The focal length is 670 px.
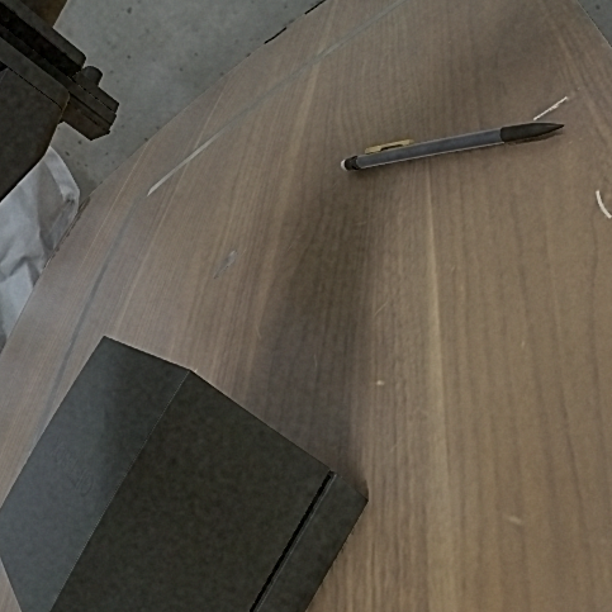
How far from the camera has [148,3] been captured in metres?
0.81

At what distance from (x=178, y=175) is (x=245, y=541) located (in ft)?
1.75

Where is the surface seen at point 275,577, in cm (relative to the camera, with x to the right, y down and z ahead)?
(-1.2, 8.4, 19.9)

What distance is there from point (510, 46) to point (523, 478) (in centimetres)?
27.2

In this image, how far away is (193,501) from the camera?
0.598ft

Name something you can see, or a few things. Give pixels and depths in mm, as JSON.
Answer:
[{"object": "writing utensil", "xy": [480, 140], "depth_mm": 298}]

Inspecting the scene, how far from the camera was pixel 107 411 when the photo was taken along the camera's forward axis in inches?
8.10

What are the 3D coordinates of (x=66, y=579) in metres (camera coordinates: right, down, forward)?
(-0.066, 0.071, 0.163)

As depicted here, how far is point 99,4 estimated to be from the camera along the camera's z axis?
81.4 centimetres

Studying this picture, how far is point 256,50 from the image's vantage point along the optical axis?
841mm

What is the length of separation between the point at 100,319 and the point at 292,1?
478 mm

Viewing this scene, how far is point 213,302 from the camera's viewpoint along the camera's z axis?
0.41 meters

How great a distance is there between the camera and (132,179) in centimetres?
83.6

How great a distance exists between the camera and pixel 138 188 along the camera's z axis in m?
0.77
